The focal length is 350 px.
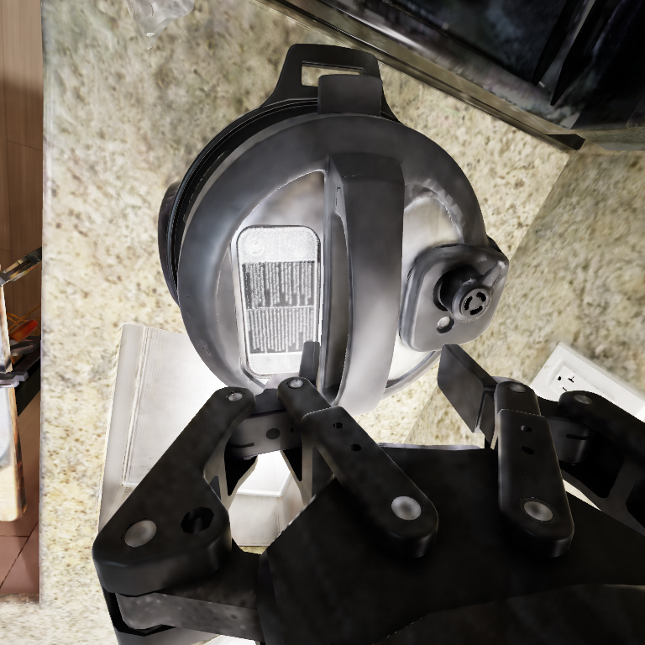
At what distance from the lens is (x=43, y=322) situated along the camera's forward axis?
45.0cm

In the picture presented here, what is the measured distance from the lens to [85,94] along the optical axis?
13.77 inches

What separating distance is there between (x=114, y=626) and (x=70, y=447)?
0.62m

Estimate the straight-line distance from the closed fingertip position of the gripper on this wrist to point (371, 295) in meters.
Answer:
0.03

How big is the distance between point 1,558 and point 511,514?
1.16m

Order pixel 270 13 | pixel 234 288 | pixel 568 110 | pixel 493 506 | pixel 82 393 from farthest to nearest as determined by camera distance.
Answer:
pixel 82 393, pixel 568 110, pixel 270 13, pixel 234 288, pixel 493 506

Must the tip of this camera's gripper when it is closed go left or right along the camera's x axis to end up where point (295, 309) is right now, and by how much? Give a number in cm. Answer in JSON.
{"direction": "left", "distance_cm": 4.5}

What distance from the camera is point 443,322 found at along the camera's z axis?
0.25 metres

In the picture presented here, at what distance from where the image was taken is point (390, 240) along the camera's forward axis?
174 mm

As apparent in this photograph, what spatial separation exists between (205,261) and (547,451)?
0.602 ft

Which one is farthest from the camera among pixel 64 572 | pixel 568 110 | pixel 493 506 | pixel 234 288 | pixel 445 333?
pixel 64 572

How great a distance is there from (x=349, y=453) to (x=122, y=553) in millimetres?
46

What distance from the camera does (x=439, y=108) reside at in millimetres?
411

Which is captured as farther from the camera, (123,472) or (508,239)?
(123,472)

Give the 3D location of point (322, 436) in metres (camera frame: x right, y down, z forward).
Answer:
(0.000, 0.028, 0.084)

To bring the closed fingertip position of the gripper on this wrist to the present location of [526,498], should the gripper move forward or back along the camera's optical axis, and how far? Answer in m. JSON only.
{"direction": "back", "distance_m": 0.097}

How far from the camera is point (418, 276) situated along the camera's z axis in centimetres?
22.3

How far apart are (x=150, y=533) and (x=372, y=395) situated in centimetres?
16.3

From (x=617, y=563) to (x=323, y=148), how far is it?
19.2 cm

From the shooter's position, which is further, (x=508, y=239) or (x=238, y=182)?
(x=508, y=239)

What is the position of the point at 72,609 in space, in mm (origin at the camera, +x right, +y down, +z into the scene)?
(-539, 619, 745)

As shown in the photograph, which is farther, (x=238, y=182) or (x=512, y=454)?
(x=238, y=182)

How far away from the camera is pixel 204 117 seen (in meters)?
0.38

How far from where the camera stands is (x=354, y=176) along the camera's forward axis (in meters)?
0.18

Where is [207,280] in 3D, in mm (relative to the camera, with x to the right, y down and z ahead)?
(-68, -25, 206)

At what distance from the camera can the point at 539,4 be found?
1.097ft

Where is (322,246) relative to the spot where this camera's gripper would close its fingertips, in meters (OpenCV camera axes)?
(-0.027, -0.063, 0.044)
